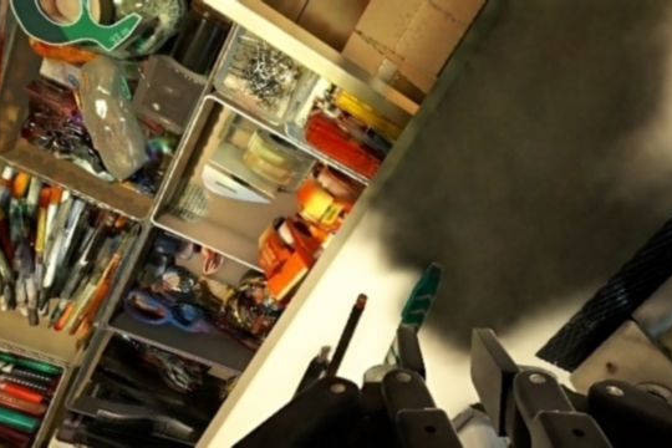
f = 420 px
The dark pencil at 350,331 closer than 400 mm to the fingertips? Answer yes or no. yes
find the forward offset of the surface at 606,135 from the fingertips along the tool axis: 128 mm
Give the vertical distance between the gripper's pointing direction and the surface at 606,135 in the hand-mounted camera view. 90 mm up
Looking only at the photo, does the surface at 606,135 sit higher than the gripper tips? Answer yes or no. yes
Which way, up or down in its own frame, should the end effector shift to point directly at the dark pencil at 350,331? down
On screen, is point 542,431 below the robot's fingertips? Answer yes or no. yes
